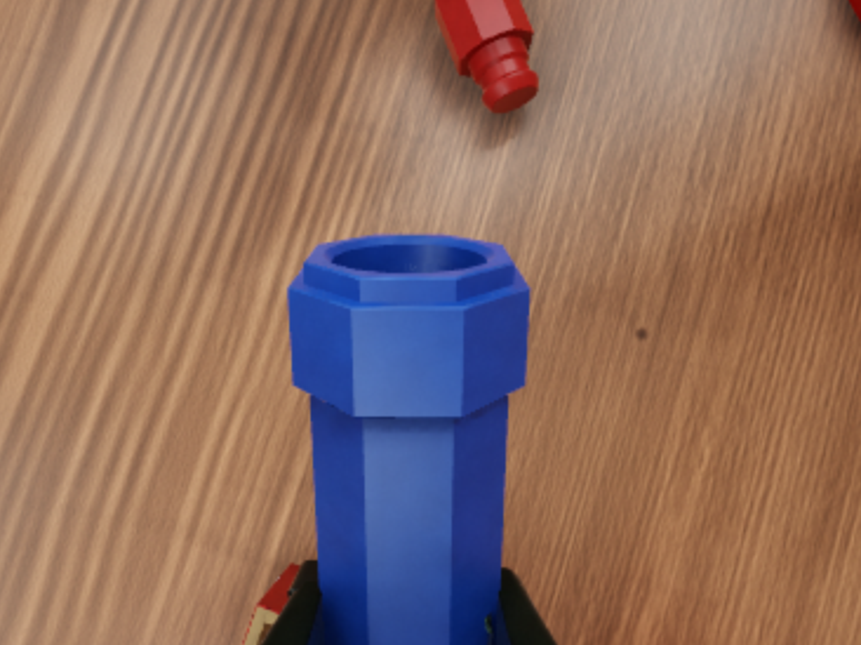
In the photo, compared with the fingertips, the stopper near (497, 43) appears higher.
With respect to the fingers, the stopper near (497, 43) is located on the right.
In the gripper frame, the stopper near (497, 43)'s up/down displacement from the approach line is 0.071 m up.
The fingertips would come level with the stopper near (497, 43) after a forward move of 0.155 m.
